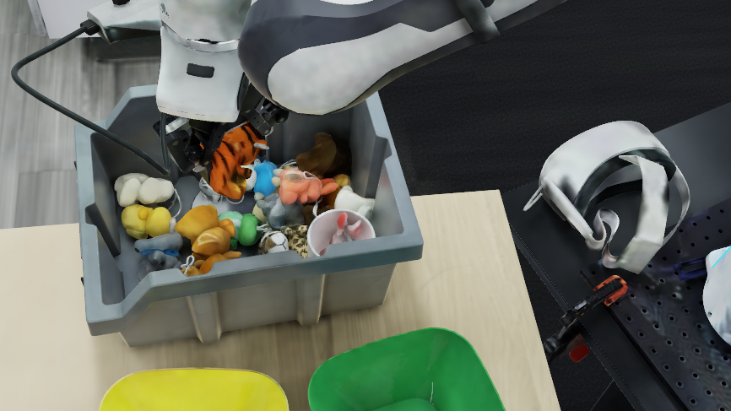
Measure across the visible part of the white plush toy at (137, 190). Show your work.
True size ≈ 8.2 cm
Endpoints: (114, 186), (180, 200)
Size in pixels = √((180 − 114)² + (200 − 186)²) = 67 px
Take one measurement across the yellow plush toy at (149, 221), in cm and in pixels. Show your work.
True size ≈ 6.6 cm
Endpoints: (121, 221), (175, 221)
Size in pixels = 175 − 121 = 54 px
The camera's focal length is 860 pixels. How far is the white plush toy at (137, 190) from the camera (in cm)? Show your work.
Distance from the camera = focal length × true size / size in pixels = 860 × 8.2 / 67 = 105.3 cm
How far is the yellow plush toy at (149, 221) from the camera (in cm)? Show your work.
Distance from the camera = focal length × true size / size in pixels = 860 × 6.6 / 54 = 105.1 cm
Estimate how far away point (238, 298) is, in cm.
94.8
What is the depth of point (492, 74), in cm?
250.9
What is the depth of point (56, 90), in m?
2.320
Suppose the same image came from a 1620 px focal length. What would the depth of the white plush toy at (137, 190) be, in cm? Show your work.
Distance from the camera = focal length × true size / size in pixels = 1620 × 8.2 / 67 = 198.3 cm
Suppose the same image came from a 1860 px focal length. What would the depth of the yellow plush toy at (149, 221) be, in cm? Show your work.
Distance from the camera = focal length × true size / size in pixels = 1860 × 6.6 / 54 = 227.3 cm
